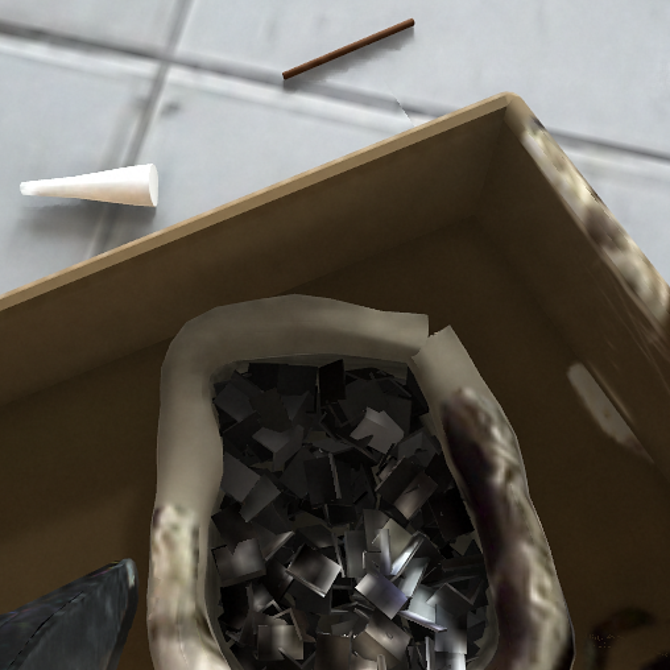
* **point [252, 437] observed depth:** 18.9 centimeters
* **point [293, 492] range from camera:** 19.9 centimeters
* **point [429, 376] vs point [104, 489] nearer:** point [429, 376]
